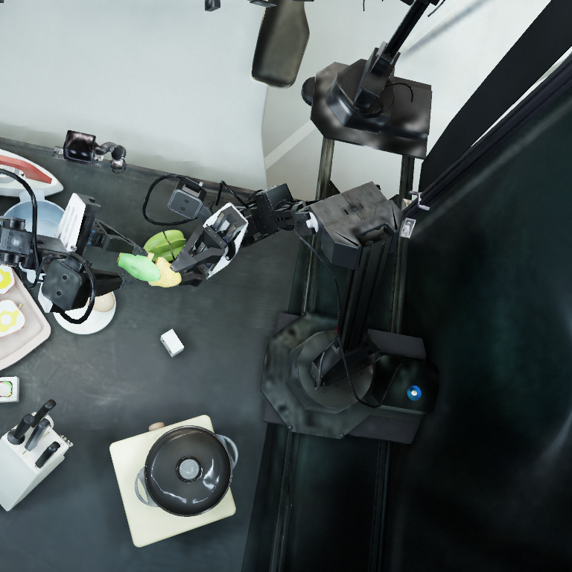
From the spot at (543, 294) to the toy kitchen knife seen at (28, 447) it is 71.7 cm.
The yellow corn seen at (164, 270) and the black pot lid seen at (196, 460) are 26.2 cm apart.
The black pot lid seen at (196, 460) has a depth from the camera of 93.4 cm.
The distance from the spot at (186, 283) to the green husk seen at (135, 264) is 10.3 cm.
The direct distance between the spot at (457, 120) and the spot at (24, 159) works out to 74.8 cm.
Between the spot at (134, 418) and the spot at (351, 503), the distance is 38.7 cm.
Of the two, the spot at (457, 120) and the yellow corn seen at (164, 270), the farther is the spot at (457, 120).
